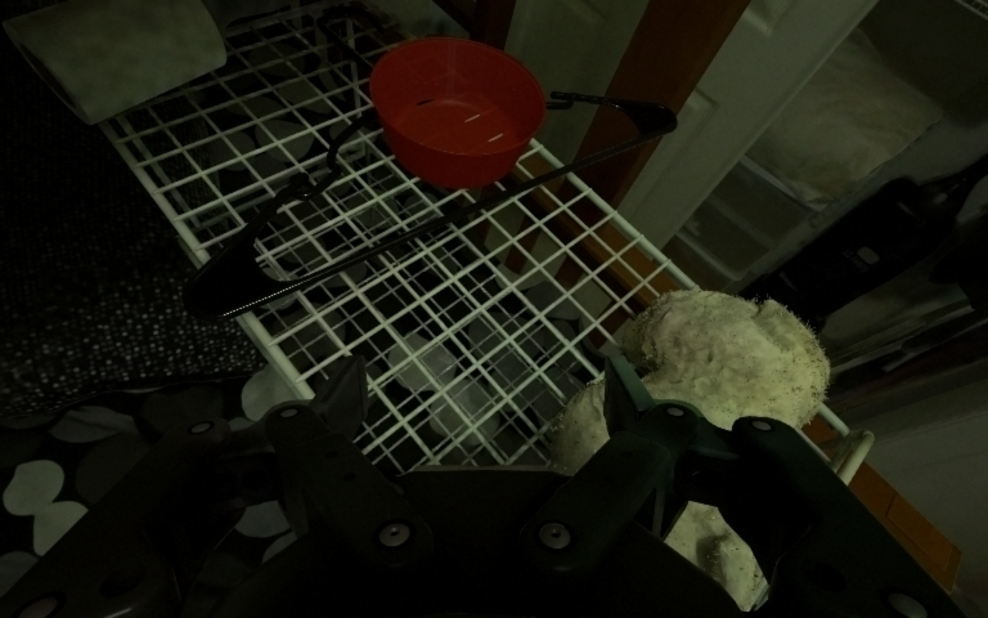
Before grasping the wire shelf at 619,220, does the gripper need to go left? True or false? false
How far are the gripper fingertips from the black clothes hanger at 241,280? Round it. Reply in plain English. Approximately 18 centimetres.
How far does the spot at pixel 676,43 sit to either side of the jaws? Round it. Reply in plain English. Roughly 18 centimetres right for the spot at pixel 676,43.
